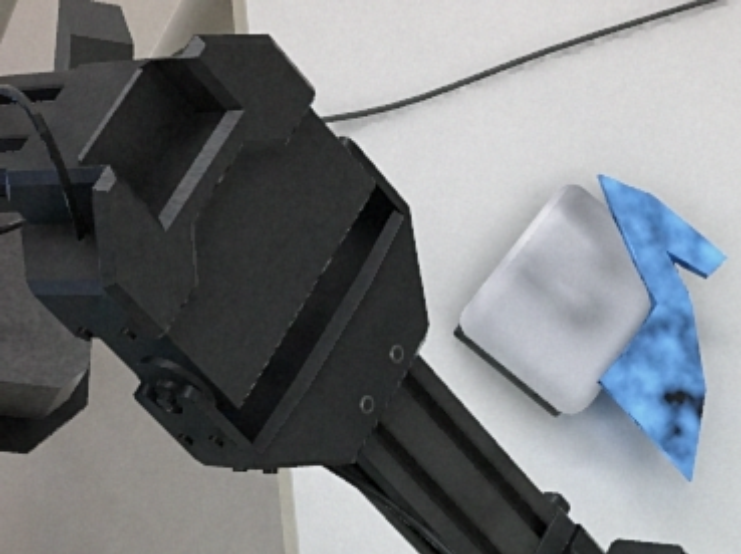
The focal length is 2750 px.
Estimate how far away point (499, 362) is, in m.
1.27
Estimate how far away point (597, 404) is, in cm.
129.2
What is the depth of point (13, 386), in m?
1.11
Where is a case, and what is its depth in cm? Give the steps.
Pixel: (615, 322)
Endpoints: (518, 239), (704, 384)
Span in pixels = √((704 - 518)² + (384 - 239)²) = 236 px
Real span ≈ 10.9 cm
Depth = focal length · real span / span in pixels = 2750 · 10.9 / 236 = 127.0 cm
